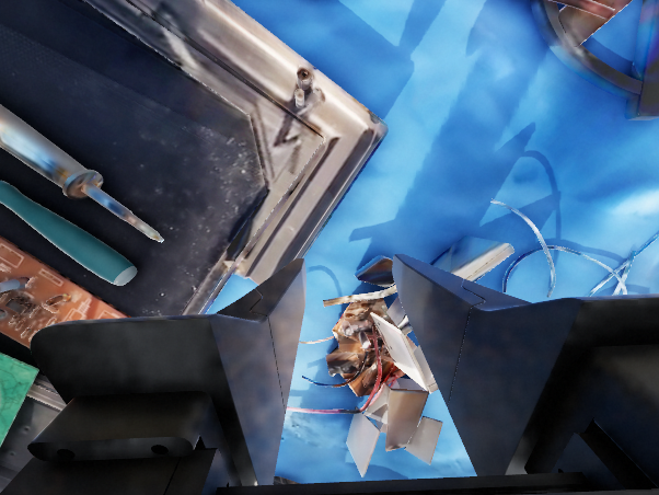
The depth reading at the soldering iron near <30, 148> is 12.5 cm.
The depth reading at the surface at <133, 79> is 13.9 cm.
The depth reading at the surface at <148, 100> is 14.1 cm.
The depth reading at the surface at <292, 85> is 14.6 cm.
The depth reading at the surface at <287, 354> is 7.6 cm.
